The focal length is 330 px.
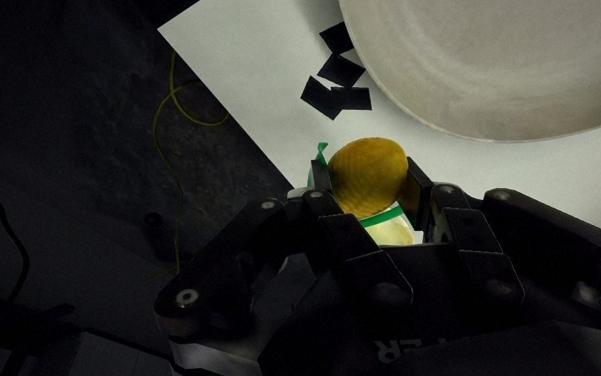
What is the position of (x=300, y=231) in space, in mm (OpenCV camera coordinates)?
(0, 16, 124)

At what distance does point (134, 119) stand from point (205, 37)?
1074 mm

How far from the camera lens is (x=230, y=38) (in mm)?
199

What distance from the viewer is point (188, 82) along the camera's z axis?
3.371 ft

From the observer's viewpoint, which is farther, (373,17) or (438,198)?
(373,17)

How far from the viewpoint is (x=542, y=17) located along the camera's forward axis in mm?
189

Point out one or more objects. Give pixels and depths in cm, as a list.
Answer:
- toy corn (371, 182): 14.9 cm

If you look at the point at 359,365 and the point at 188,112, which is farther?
the point at 188,112

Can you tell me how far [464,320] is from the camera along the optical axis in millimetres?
75

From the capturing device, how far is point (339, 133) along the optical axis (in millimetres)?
251

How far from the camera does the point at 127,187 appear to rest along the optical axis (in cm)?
136.7

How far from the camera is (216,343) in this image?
0.08 m

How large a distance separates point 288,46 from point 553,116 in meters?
0.18

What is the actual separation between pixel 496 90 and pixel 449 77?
0.04 metres

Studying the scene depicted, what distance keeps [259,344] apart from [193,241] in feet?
5.48

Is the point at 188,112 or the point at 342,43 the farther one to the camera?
the point at 188,112

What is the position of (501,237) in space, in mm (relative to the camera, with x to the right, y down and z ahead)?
(74, 18, 123)

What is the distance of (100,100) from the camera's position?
1.08 m
